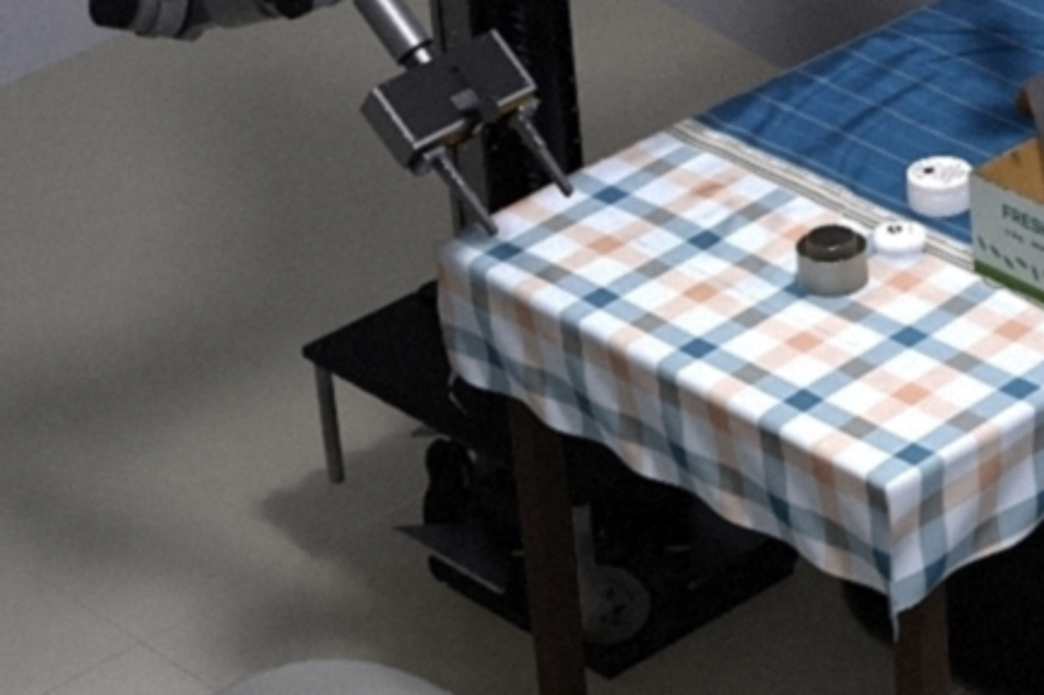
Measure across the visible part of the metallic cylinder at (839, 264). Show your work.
Physical span ≈ 7.2 cm
Endpoints: (796, 264), (868, 264)
Apparent span = 868 − 796 = 72 px
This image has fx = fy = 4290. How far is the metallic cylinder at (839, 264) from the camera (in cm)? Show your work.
Distance = focal length × physical span ÷ apparent span = 4290 × 7.2 ÷ 72 = 429.0 cm
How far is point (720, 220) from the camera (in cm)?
449.5
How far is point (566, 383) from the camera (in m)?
4.405
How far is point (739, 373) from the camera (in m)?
4.218
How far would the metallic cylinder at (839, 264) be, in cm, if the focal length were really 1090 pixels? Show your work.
Distance = focal length × physical span ÷ apparent span = 1090 × 7.2 ÷ 72 = 109.0 cm
